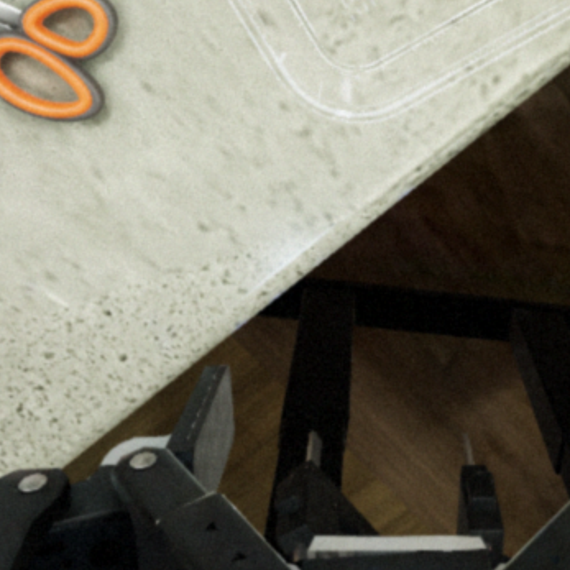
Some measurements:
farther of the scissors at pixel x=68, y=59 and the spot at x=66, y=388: the spot at x=66, y=388
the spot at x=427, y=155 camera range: 43 centimetres
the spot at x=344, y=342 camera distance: 114 centimetres
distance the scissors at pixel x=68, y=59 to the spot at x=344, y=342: 78 centimetres
